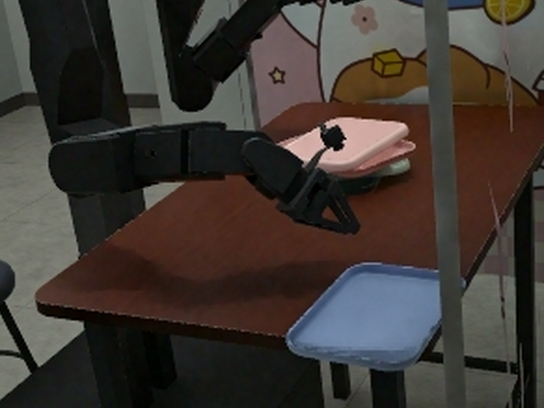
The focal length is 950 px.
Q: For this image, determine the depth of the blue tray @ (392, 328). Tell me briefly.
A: Approximately 1.17 m.
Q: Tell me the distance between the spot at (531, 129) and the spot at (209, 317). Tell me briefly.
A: Just about 0.85 m.
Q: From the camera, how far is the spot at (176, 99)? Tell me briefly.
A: Somewhere near 1.93 m.
